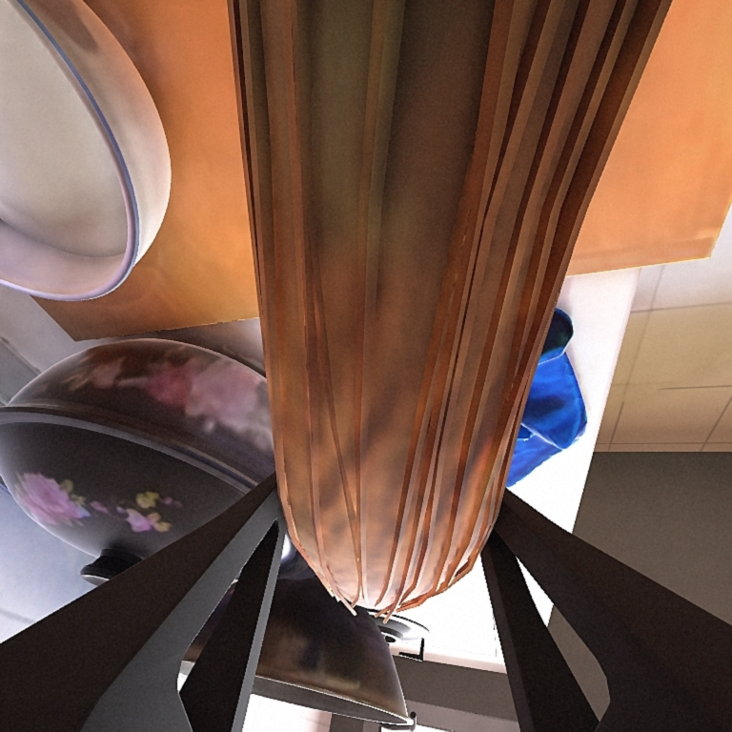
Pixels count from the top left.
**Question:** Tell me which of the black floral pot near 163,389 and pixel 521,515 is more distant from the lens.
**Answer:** The black floral pot near 163,389.

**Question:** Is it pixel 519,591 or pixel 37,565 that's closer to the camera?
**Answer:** Pixel 519,591.

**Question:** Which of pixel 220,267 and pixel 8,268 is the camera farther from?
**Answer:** Pixel 220,267.

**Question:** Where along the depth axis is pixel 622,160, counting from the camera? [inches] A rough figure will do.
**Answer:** 6 inches.

